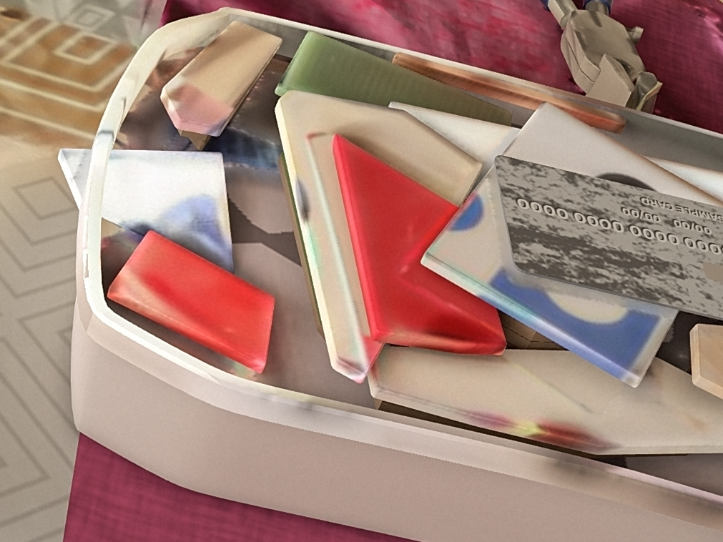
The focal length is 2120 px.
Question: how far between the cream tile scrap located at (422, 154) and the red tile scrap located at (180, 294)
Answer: 9 cm

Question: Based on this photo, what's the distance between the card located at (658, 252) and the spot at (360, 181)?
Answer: 9 cm

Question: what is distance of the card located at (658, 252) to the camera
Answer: 61 cm

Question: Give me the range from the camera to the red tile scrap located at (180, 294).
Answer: 57 cm

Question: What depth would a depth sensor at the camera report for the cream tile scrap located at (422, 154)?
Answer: 62 cm

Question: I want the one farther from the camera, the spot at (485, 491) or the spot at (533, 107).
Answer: the spot at (533, 107)

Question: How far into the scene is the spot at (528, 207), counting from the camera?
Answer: 61 cm

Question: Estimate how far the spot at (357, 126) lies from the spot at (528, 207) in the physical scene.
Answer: 6 cm

